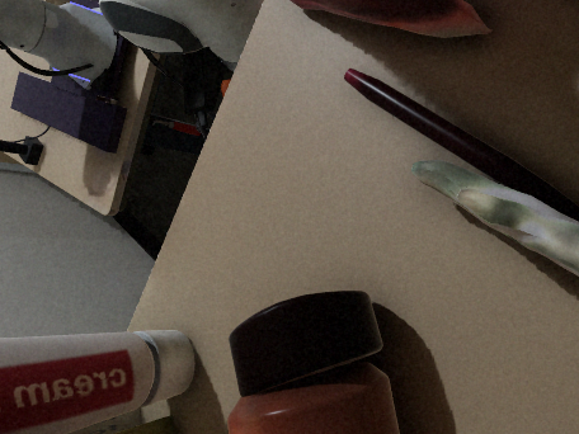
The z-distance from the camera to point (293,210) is 0.204 meters.
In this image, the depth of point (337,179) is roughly 0.191 meters.
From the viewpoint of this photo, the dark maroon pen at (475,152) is 0.149 meters away.
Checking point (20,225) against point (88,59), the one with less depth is point (88,59).
